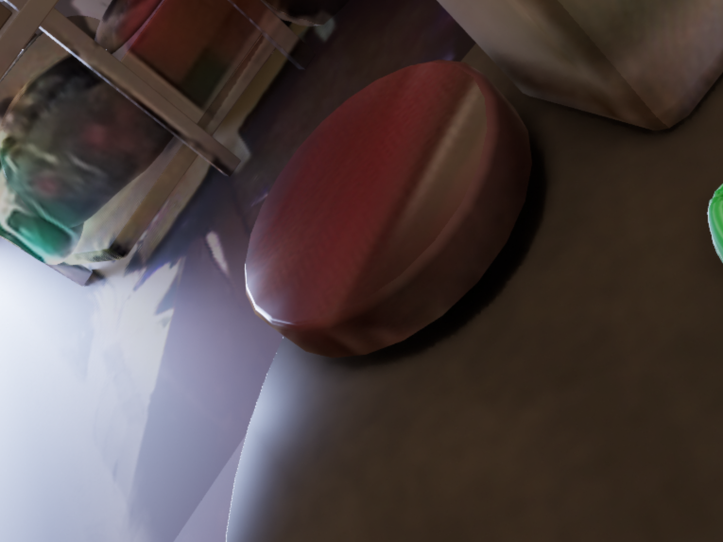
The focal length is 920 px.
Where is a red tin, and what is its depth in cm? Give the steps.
Position in the image: (336, 239)
Edges: (273, 328), (504, 96)
Span in the image = √((504 − 273)² + (328 − 96)²) = 327 px
True span ≈ 13.5 cm
Distance = focal length × true span ÷ span in the image = 920 × 13.5 ÷ 327 = 38.0 cm
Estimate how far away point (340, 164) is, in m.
0.42
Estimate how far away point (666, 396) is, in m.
0.30
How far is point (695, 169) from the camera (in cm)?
33.2
